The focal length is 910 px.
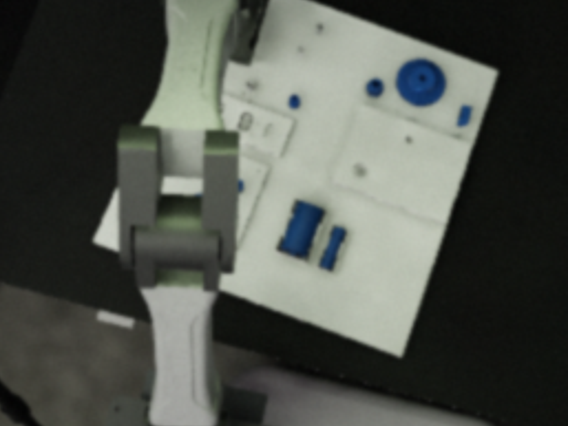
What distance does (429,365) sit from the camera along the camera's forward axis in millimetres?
1059

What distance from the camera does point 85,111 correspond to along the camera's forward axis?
111.8cm

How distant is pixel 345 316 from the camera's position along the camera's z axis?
3.487 ft

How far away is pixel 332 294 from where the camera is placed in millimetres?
1068

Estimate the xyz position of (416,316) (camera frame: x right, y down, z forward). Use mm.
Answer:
(157, 123, 1072)

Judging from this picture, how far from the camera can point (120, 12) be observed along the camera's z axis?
114.9 cm

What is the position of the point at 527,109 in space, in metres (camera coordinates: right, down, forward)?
(0.308, -0.132, 1.134)

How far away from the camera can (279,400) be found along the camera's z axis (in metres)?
1.556

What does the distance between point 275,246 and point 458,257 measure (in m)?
0.222

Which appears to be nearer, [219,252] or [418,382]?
[219,252]

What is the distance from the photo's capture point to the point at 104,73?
1.130 metres

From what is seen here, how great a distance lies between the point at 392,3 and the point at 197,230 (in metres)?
0.567

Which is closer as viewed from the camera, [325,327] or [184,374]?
[184,374]

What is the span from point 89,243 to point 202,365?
1.049ft

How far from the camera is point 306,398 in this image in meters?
1.558

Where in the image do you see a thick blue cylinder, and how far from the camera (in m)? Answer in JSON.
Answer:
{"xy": [306, 221], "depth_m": 1.053}

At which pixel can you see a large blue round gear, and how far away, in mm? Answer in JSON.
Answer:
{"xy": [414, 82], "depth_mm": 1109}

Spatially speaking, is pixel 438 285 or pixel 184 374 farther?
pixel 438 285

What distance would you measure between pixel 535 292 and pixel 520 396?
0.409ft
